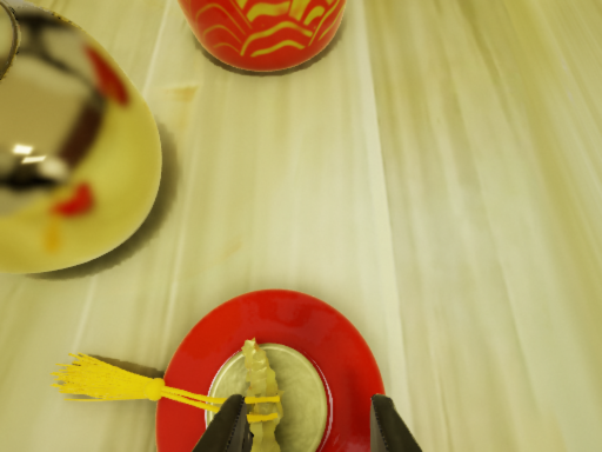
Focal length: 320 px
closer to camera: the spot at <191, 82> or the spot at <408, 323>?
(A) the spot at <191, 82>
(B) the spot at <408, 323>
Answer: B
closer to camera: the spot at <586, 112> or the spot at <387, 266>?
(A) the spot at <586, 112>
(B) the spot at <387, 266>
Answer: B
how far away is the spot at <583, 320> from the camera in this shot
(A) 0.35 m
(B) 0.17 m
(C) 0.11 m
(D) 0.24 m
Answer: B
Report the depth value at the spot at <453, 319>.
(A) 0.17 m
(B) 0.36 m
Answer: A
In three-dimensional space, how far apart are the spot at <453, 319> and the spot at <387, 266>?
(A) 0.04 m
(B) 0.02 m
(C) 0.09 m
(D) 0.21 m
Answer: A
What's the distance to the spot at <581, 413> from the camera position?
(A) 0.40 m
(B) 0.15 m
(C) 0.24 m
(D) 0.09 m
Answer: B
